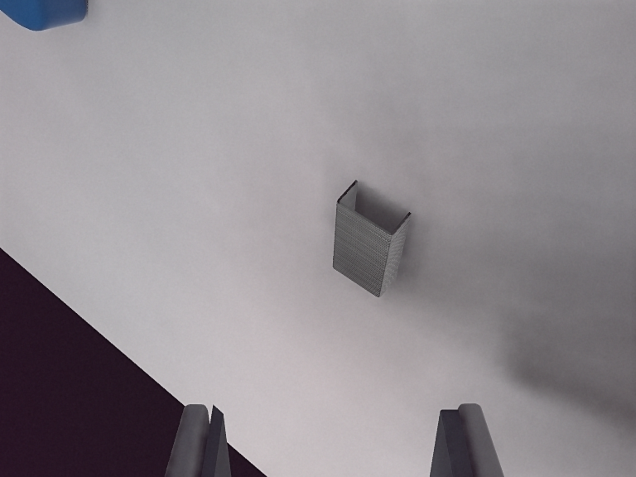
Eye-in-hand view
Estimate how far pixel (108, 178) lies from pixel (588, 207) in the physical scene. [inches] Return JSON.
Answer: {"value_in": 6.2}
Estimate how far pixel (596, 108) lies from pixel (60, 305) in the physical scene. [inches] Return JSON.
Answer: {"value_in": 51.0}
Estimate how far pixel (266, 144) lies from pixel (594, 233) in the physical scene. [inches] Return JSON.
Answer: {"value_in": 2.6}
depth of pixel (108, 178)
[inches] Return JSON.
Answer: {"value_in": 8.2}
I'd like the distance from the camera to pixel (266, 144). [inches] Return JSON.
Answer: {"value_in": 5.2}
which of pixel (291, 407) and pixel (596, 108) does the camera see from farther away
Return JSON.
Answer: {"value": "pixel (291, 407)"}
